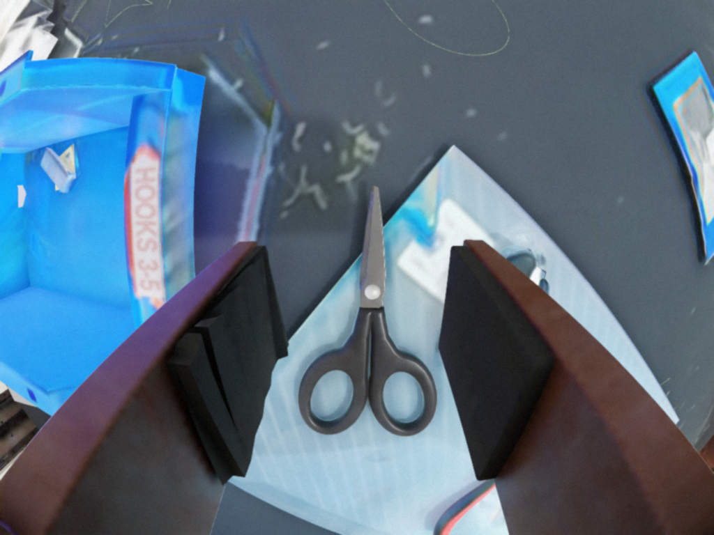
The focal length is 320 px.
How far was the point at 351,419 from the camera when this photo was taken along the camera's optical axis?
0.140 metres

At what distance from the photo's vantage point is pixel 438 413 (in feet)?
0.484

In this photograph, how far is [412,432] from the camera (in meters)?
0.142

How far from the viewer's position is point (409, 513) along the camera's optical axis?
0.168 meters

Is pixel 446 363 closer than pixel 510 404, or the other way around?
pixel 510 404

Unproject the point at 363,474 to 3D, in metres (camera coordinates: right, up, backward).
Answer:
(0.004, -0.123, -0.159)

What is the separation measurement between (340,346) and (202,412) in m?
0.107

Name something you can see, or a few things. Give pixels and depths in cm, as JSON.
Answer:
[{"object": "black scissors", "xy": [390, 353], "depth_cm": 13.2}]

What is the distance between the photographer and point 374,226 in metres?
0.122

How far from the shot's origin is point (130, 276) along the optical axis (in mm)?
97

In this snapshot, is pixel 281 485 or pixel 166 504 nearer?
pixel 166 504

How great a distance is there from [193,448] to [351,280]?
10.5cm

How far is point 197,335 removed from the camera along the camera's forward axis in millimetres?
32

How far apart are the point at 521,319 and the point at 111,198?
0.181 metres

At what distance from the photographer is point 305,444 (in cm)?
15.4

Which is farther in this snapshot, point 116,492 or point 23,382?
point 23,382

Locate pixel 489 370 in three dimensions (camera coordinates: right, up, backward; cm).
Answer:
(1.8, -1.4, -3.9)

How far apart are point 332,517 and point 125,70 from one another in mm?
264
